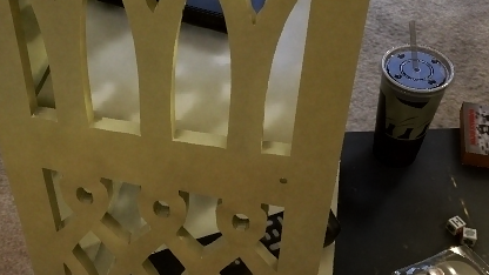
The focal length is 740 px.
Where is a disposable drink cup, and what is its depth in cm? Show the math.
Location: (403, 132)
Endpoints: (376, 120), (426, 132)
Size in pixels = √((426 − 376)² + (132 − 120)²) = 51 px
True size ≈ 6.5 cm
Depth = focal length × true size / size in pixels = 740 × 6.5 / 51 = 94.3 cm
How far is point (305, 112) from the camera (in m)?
0.438
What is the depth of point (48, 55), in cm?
45.8
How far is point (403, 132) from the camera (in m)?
0.954
